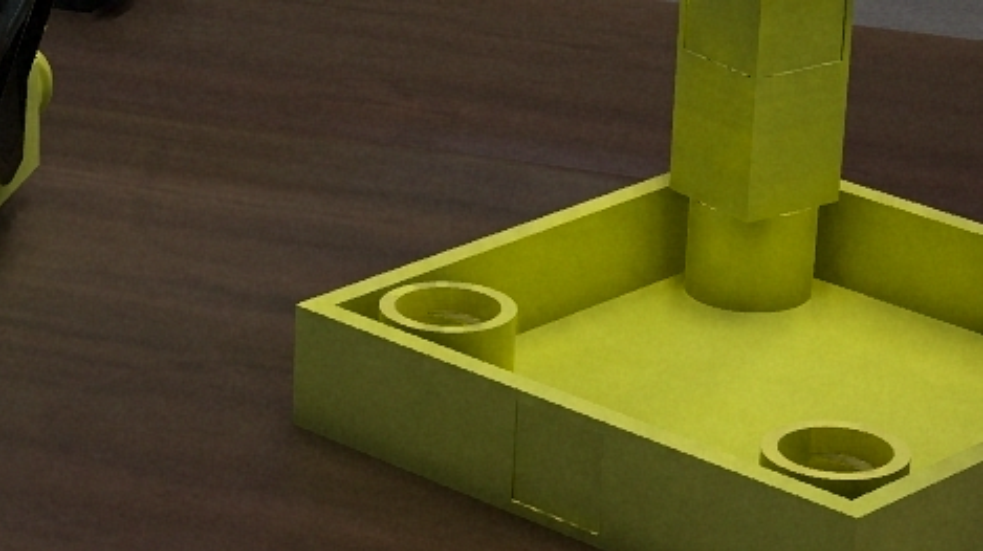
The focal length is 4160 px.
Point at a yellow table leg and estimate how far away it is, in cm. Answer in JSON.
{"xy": [755, 135], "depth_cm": 100.9}
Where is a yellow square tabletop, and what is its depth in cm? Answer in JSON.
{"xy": [594, 371], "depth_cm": 99.5}
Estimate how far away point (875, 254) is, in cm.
103.8
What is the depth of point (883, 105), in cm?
119.4
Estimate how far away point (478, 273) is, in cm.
99.9
